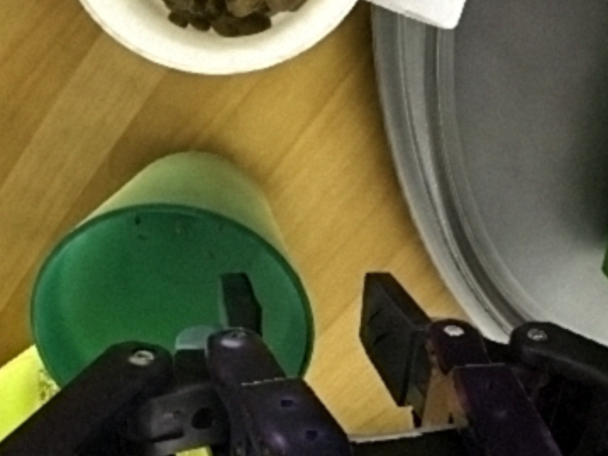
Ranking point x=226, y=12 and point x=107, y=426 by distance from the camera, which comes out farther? point x=226, y=12
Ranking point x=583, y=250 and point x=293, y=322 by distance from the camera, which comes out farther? point x=583, y=250
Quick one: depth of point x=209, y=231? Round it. 23 centimetres
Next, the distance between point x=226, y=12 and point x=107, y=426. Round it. 13 centimetres
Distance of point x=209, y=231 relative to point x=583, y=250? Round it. 16 centimetres
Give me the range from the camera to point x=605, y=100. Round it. 22 centimetres
